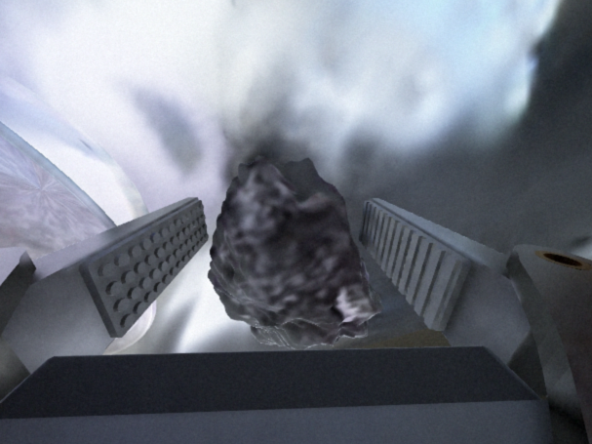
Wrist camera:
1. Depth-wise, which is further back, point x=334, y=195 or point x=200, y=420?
point x=334, y=195
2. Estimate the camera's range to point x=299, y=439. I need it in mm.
15
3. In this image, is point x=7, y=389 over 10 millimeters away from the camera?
yes
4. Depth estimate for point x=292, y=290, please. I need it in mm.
96
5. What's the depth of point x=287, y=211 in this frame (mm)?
82
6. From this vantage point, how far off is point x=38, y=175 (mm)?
98
